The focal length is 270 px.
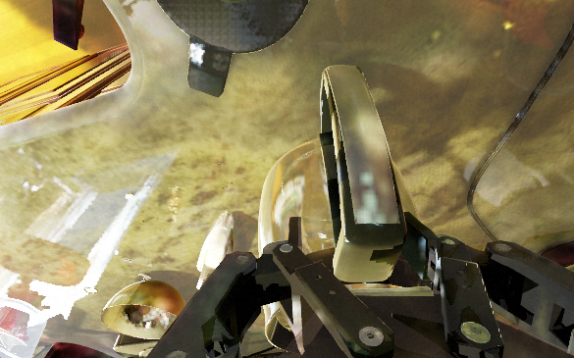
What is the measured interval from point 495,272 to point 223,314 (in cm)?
10.7

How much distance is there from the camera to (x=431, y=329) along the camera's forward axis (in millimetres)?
73

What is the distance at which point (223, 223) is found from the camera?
33.8 centimetres

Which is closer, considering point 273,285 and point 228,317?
point 228,317

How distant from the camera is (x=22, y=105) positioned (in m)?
0.485

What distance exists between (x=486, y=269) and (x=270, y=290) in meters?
0.090

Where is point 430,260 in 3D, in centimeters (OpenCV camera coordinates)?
(6.7, 3.8, 12.4)

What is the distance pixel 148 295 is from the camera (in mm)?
391

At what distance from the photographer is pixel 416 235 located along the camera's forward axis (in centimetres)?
13.5

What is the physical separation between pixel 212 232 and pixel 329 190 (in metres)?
0.182

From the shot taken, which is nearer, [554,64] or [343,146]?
[343,146]

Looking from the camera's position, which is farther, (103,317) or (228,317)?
(103,317)

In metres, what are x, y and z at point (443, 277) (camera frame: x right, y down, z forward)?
(0.051, 0.032, 0.087)

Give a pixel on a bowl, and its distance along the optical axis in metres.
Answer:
(154, 299), 0.389 metres

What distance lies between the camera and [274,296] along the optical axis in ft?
0.378

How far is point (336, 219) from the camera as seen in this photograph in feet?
0.587

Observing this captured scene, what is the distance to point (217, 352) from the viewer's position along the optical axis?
0.074 meters

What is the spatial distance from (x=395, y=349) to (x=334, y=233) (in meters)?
0.105
